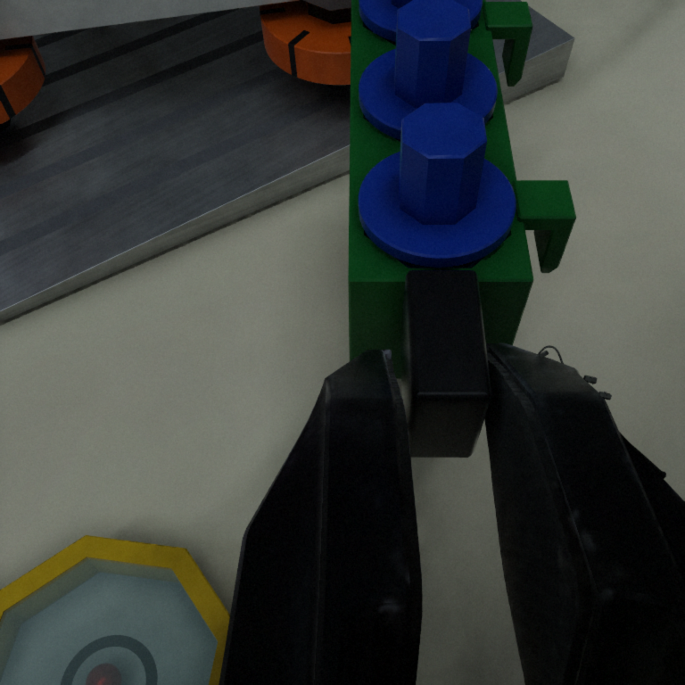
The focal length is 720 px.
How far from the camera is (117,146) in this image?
0.680ft

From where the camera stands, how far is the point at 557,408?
0.07 metres

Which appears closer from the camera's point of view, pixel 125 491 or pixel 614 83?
pixel 125 491

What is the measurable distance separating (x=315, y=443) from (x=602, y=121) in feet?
0.62

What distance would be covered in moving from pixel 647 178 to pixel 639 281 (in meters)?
0.04

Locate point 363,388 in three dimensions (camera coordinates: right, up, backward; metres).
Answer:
(0.002, -0.005, -0.081)

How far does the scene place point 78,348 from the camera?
176 millimetres

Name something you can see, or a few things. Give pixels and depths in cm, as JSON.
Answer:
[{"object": "blue flanged cylinder", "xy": [430, 226], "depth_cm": 10.3}]

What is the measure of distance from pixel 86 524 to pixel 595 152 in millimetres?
174

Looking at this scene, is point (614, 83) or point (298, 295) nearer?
point (298, 295)

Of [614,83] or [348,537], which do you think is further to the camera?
[614,83]

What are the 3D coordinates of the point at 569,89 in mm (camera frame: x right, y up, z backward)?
(74, 82, -236)

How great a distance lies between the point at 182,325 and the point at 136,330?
0.01 meters

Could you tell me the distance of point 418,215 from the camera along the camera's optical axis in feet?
0.34

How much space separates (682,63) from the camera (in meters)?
0.24

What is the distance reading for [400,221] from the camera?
0.10 m

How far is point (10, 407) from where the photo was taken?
16.6 centimetres

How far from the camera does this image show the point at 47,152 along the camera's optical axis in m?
0.21
